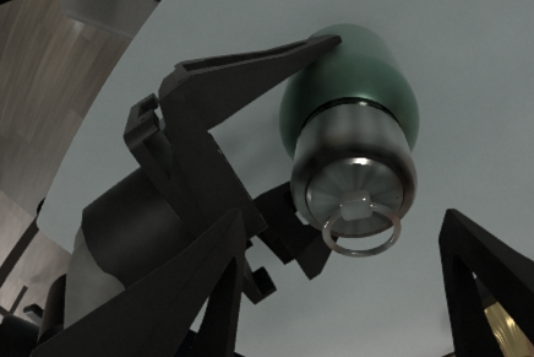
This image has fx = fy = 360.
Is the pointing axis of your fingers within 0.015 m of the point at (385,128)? no
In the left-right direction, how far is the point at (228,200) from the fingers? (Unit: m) Should be 0.044 m left.
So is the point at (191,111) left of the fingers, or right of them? Left, that's it.
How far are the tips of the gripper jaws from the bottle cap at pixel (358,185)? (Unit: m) Approximately 0.013 m.
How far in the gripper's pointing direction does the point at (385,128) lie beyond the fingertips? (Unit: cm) Something like 2.3 cm.
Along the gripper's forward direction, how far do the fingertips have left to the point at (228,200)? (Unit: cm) Approximately 2.5 cm.
